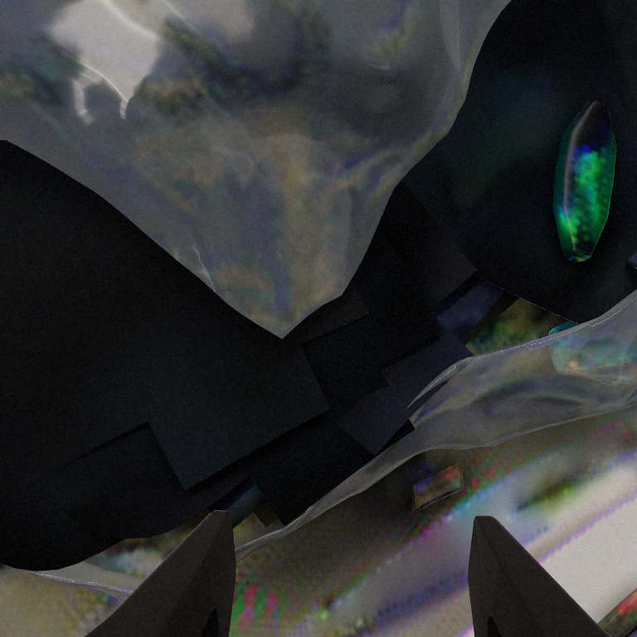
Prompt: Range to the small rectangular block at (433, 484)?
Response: About 214 mm

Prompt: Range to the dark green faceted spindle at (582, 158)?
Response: About 224 mm

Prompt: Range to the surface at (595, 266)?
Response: About 222 mm

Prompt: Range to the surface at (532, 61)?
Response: About 246 mm

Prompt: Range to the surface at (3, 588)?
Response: About 189 mm

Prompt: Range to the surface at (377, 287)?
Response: About 197 mm

